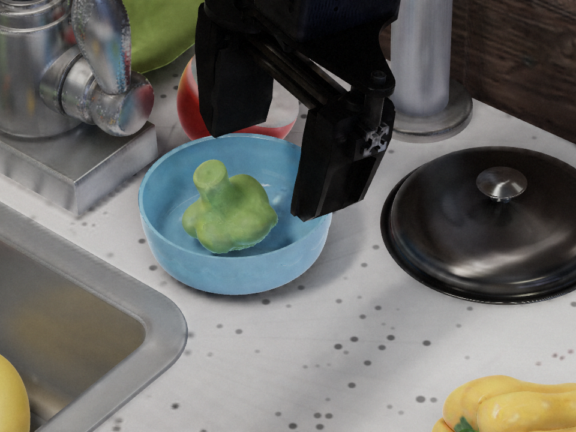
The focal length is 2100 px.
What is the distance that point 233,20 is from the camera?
0.753 metres

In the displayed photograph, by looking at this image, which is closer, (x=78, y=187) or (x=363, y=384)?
(x=363, y=384)

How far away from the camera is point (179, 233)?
836mm

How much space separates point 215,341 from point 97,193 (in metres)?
0.096

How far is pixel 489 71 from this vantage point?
2.925 feet

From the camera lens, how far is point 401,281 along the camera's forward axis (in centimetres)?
81.9

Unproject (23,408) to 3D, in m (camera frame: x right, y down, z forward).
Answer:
(-0.104, 0.076, 0.826)

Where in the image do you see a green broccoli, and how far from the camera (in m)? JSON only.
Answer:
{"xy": [237, 207], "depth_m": 0.811}

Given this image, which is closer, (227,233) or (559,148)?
(227,233)

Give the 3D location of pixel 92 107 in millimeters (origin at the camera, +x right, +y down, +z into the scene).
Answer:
(-78, -43, 835)

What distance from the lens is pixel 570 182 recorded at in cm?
84.6

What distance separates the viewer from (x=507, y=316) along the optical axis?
2.634 ft

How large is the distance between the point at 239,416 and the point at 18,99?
0.173 metres

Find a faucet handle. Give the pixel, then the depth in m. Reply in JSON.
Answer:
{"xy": [123, 91], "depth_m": 0.828}

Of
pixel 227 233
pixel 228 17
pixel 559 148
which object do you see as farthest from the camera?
pixel 559 148

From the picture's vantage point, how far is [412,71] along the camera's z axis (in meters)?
0.873

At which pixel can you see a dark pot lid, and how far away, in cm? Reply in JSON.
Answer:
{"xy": [561, 221], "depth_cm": 82.7}

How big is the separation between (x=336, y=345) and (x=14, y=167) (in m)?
0.164

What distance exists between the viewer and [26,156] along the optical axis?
0.854 m

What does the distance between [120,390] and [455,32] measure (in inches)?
8.98
